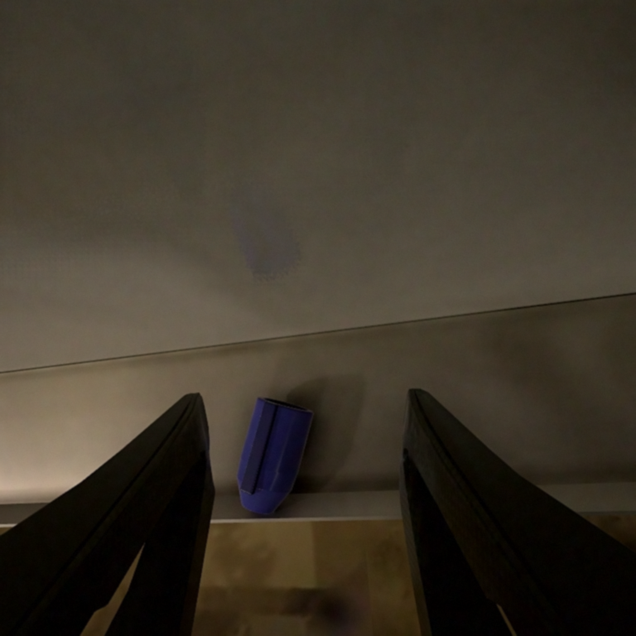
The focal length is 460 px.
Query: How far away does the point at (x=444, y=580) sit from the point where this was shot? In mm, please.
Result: 79 mm
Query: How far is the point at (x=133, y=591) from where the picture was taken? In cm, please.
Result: 7.9 cm
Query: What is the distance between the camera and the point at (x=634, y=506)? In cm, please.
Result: 11.9 cm
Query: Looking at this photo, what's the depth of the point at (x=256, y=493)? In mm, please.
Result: 138 mm
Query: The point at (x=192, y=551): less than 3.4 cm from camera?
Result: no
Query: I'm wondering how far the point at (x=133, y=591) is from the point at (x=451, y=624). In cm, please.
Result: 5.4 cm
